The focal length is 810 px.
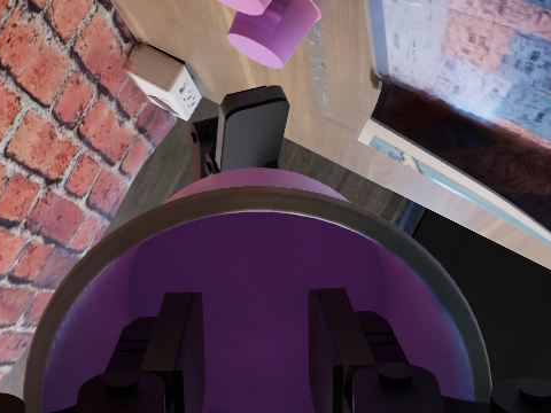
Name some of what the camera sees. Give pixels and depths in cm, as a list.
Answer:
- white box (152,76): 104.4 cm

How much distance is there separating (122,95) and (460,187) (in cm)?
58.6

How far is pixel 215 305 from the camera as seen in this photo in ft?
0.588

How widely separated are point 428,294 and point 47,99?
2.802ft

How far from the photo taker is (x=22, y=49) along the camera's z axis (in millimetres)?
819

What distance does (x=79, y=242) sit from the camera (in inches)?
49.38

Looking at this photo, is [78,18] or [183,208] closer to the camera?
[183,208]

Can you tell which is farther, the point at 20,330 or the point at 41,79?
the point at 20,330

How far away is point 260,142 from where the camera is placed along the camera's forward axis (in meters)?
0.279

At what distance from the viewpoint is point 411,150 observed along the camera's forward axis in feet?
2.273

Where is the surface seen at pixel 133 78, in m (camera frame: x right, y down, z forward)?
(-0.187, -0.169, 1.071)

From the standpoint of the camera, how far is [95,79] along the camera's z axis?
102.8 centimetres

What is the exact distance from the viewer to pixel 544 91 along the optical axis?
22.50 inches

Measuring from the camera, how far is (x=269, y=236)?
0.576 feet

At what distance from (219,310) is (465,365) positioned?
6.5 centimetres

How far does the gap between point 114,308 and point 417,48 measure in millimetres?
481

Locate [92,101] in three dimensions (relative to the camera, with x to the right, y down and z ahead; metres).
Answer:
(-0.237, -0.136, 1.050)

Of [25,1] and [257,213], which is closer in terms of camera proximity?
[257,213]
